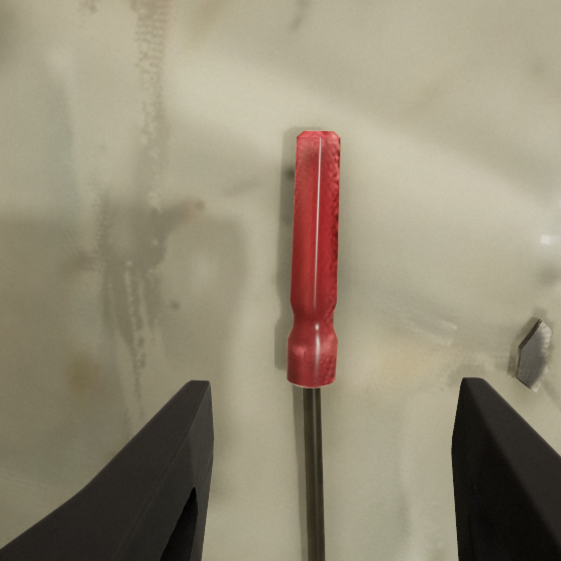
The scene depth at the red screwdriver at (317, 162) is 18.7 cm.
The scene depth at the spot at pixel (123, 459) is 8.8 cm.
The scene depth at the spot at pixel (314, 274) is 19.2 cm.
The scene depth at the spot at pixel (545, 443) is 8.8 cm.
The scene depth at the spot at pixel (327, 214) is 19.1 cm.
The scene depth at the spot at pixel (466, 432) is 10.5 cm.
Of the spot at pixel (303, 317) and the spot at pixel (507, 533), the one nearer the lens is the spot at pixel (507, 533).
